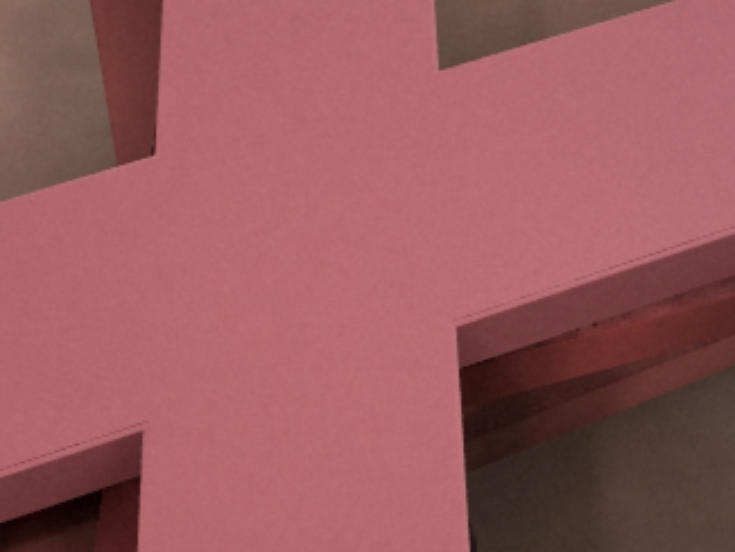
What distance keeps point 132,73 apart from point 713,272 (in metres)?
0.09

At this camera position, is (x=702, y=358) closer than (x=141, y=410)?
No

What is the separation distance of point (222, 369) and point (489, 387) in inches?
1.50

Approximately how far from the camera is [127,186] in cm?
18.7

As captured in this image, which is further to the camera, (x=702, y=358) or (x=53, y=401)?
(x=702, y=358)

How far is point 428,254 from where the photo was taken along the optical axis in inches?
7.22

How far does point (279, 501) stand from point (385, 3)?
2.77 inches

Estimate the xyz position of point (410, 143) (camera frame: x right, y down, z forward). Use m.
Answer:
(0.005, -0.016, 0.192)

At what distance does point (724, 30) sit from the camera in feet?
0.67

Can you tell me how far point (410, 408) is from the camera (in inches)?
6.79

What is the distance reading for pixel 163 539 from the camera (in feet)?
0.54

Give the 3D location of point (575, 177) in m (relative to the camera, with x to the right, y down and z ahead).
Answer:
(0.025, -0.012, 0.190)

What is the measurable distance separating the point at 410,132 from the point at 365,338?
0.097ft

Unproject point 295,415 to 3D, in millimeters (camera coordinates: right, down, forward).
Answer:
(-8, 15, 172)

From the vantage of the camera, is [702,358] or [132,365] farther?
[702,358]

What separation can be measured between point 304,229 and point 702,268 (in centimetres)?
4.8

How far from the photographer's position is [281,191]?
18.8 cm

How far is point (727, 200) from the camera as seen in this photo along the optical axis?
18.9 centimetres

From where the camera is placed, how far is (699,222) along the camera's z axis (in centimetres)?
18.7

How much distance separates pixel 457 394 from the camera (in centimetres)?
17.4

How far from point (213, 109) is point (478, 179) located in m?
0.03
